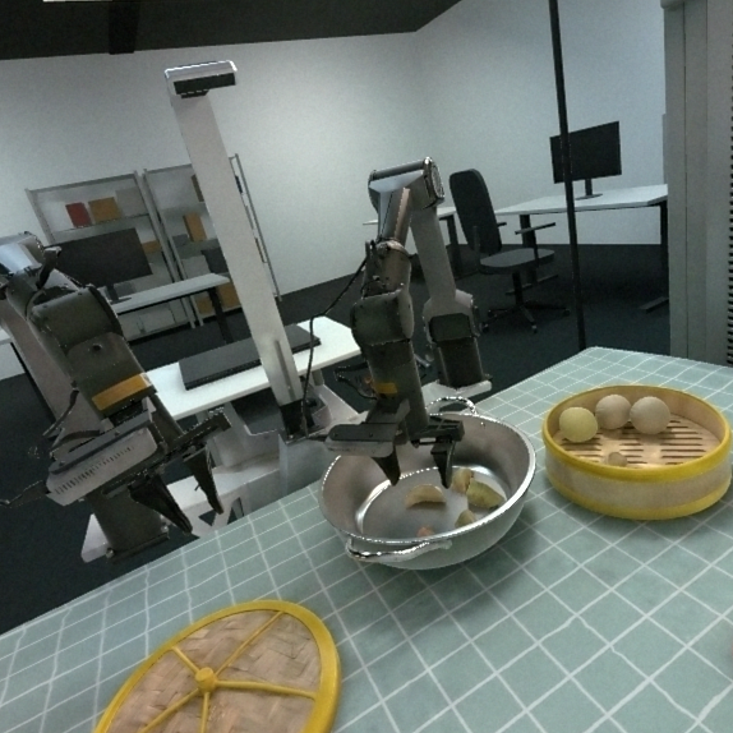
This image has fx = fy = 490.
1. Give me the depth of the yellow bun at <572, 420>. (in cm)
approx. 64.9 centimeters
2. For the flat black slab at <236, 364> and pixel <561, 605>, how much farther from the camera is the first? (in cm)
approx. 68.4 centimeters
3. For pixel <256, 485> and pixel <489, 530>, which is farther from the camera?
pixel <256, 485>
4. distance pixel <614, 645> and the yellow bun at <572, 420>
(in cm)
approx. 29.6 centimeters
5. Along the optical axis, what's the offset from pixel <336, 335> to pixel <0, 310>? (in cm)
approx. -60.1 centimeters
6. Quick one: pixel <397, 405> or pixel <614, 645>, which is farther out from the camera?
pixel <397, 405>
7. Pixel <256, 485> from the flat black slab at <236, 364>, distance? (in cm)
approx. 31.3 centimeters
